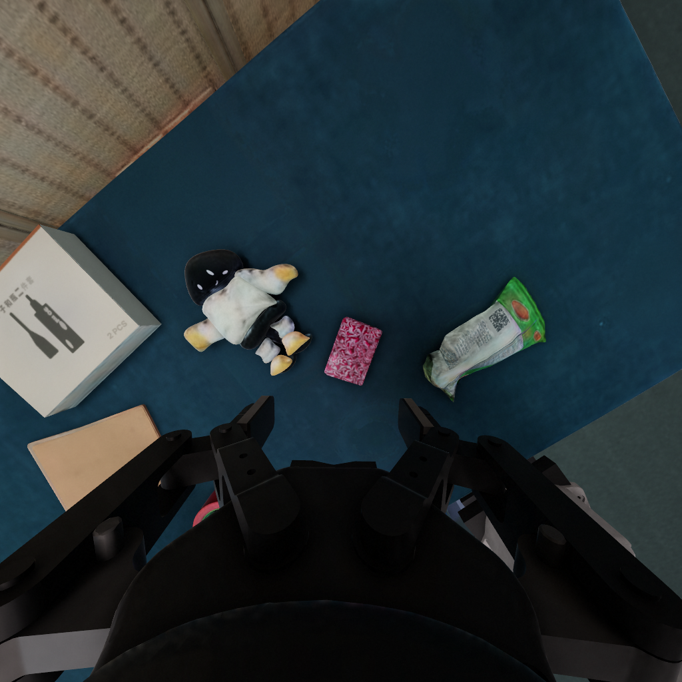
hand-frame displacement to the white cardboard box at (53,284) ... Left: 37.3 cm, then up: 9.7 cm, then forward: 15.6 cm.
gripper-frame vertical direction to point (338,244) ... Up.
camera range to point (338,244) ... 31.4 cm.
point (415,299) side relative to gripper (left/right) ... Right.
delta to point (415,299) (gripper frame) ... Right: 11.4 cm, then up: 8.0 cm, then forward: 19.0 cm.
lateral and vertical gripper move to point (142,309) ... Left: 28.7 cm, then up: 6.5 cm.
